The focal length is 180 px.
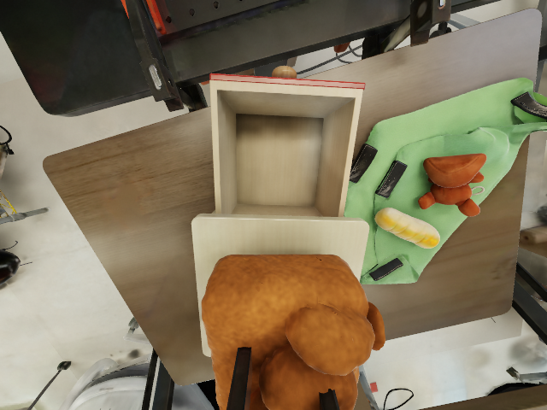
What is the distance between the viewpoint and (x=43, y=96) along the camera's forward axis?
0.21m

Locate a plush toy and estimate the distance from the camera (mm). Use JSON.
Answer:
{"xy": [450, 187], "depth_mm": 220}

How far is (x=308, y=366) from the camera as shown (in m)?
0.08

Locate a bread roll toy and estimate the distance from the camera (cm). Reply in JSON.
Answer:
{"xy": [413, 226], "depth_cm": 24.0}

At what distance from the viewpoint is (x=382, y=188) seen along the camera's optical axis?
24.7cm

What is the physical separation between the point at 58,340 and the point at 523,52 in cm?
225.3

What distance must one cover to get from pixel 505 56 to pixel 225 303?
394mm

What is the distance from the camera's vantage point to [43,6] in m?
0.19

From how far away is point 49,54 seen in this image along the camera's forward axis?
0.654 feet

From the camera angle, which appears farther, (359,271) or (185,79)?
(185,79)

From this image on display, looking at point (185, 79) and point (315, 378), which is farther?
point (185, 79)

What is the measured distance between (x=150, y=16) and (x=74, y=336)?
6.189ft

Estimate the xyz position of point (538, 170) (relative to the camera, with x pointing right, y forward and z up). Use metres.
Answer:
(1.415, 0.973, 0.185)

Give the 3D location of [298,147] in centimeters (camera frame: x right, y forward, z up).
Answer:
(3.1, 22.4, 7.1)

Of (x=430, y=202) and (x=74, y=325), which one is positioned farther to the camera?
(x=74, y=325)

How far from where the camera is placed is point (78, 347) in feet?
4.01

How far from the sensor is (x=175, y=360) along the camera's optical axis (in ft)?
1.10

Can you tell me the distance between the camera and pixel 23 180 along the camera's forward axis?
93.8 cm

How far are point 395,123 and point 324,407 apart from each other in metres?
0.28
